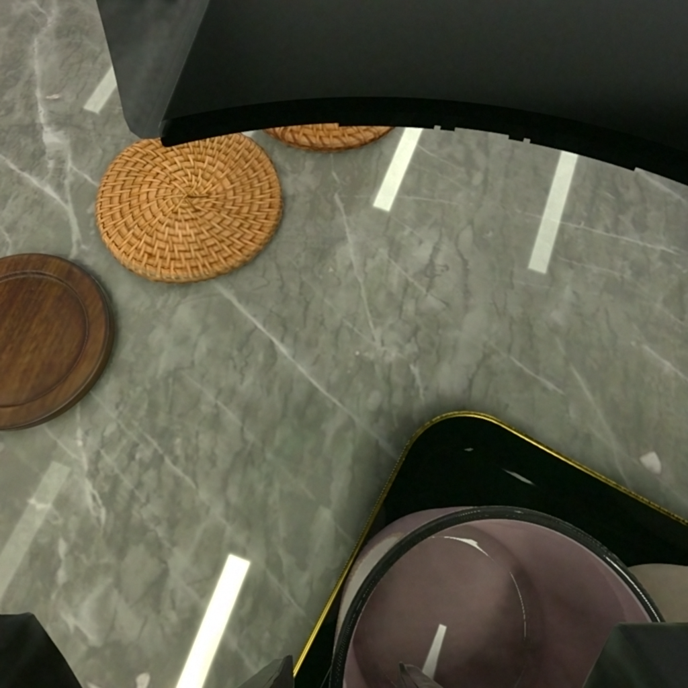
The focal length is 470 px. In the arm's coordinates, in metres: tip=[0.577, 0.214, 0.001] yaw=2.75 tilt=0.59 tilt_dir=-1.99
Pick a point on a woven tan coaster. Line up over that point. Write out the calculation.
Woven tan coaster: pixel (205, 199)
Where the gripper would land: (338, 642)
Gap right in the picture ≈ -0.072 m
Gap up in the picture ≈ 0.190 m
Picture right, in the arm's axes = (cos(yaw), sin(yaw)) = (cos(2.75), sin(2.75)) = (-0.924, 0.382)
Picture up, in the arm's axes = (-sin(yaw), cos(yaw)) = (-0.382, -0.924)
Move = gap right × picture right + gap up × picture up = -0.072 × (-0.924, 0.382) + 0.190 × (-0.382, -0.924) = (-0.006, -0.203) m
Target = tip + move = (0.577, 0.214) + (-0.006, -0.203) = (0.571, 0.011) m
Distance to move = √((-0.006)² + (-0.203)²) = 0.203 m
Lined up before the move (within 0.02 m)? 0.203 ≥ 0.02, so no
